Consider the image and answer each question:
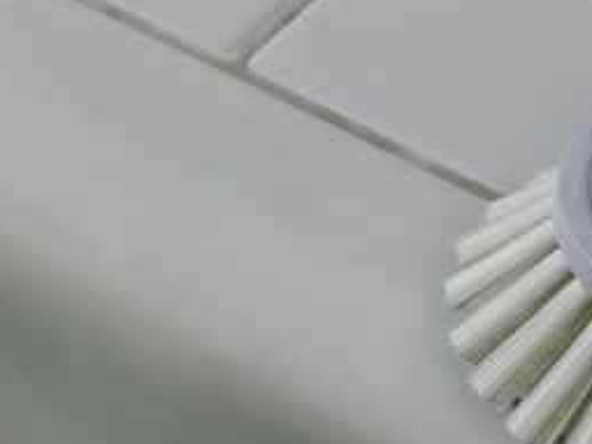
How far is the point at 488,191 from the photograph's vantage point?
0.415 m

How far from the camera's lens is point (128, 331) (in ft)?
1.332

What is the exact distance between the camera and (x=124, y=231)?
40.2 centimetres

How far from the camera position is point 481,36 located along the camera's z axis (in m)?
0.442

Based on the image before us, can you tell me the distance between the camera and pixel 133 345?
40.7 cm

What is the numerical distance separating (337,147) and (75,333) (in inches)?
1.82

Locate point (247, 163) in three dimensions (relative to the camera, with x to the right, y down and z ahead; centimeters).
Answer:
(-0.7, -0.8, 40.9)

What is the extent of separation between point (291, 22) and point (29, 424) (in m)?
0.073

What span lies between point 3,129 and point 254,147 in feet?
0.117

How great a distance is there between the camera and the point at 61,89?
416mm

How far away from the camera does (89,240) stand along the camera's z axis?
404mm

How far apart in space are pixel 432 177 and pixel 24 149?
0.192 feet

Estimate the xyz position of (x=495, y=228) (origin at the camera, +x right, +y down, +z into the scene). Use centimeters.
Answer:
(2.7, 0.1, 39.2)

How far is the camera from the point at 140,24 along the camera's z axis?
43.4cm

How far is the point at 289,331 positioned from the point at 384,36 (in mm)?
64

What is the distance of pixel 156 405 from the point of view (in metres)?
0.411

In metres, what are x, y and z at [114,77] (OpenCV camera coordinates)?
(-0.026, -0.021, 0.421)
